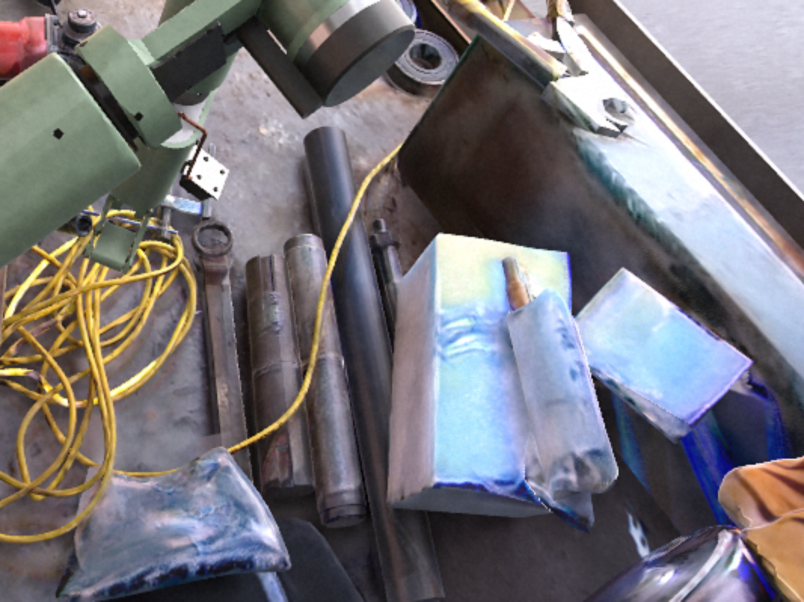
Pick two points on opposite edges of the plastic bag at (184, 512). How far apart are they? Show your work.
True size ≈ 15.9 cm
Opposite edges: (75, 530), (263, 500)
Size in pixels = √((263 − 75)² + (530 − 500)²) = 190 px
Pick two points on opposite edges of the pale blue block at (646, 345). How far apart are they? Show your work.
True size ≈ 13.4 cm
Opposite edges: (590, 298), (715, 404)
Size in pixels = √((715 − 590)² + (404 − 298)²) = 164 px
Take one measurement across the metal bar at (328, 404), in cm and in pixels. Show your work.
True size ≈ 4.2 cm
Opposite edges: (306, 408), (349, 401)
Size in pixels = √((349 − 306)² + (408 − 401)²) = 44 px
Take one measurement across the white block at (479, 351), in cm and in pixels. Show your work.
True size ≈ 24.2 cm
Opposite edges: (467, 512), (488, 240)
Size in pixels = √((488 − 467)² + (512 − 240)²) = 273 px
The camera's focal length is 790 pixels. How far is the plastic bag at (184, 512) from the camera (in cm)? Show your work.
Distance from the camera = focal length × true size / size in pixels = 790 × 15.9 / 190 = 66.1 cm
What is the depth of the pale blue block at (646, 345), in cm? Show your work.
Distance from the camera = focal length × true size / size in pixels = 790 × 13.4 / 164 = 64.5 cm
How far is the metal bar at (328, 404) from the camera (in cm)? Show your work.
Distance from the camera = focal length × true size / size in pixels = 790 × 4.2 / 44 = 75.4 cm
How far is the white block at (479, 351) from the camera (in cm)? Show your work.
Distance from the camera = focal length × true size / size in pixels = 790 × 24.2 / 273 = 70.0 cm
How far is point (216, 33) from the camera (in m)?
0.35
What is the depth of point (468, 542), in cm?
76.5
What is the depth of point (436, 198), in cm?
92.9
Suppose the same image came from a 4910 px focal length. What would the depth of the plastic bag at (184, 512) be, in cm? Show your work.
Distance from the camera = focal length × true size / size in pixels = 4910 × 15.9 / 190 = 410.9 cm
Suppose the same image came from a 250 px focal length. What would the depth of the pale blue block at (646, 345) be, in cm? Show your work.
Distance from the camera = focal length × true size / size in pixels = 250 × 13.4 / 164 = 20.4 cm
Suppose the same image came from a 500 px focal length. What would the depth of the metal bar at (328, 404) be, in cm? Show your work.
Distance from the camera = focal length × true size / size in pixels = 500 × 4.2 / 44 = 47.7 cm
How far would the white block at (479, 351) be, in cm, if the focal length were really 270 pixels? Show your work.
Distance from the camera = focal length × true size / size in pixels = 270 × 24.2 / 273 = 23.9 cm
